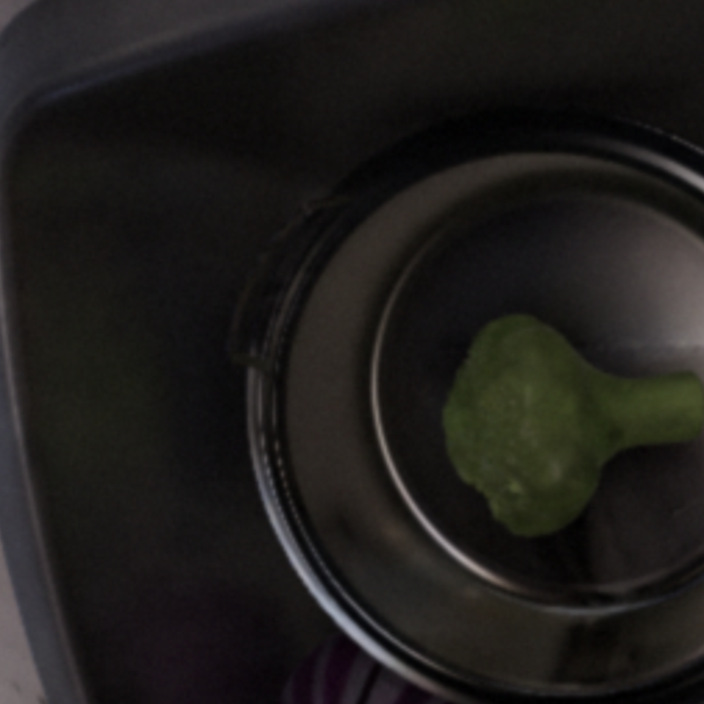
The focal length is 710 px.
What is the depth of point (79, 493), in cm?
10.4
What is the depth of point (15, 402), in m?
0.096
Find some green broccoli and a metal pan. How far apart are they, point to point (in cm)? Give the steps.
Green broccoli: pixel (535, 474), depth: about 9.6 cm
Metal pan: pixel (379, 354), depth: about 14.2 cm
Gap in the image plane: about 2.6 cm
Depth gap = 14.2 - 9.6 = 4.6 cm
Total distance = sqrt(gap in the image plane^2 + depth gap^2) = sqrt(2.6^2 + 4.6^2) = 5.3 cm
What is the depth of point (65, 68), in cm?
8.3
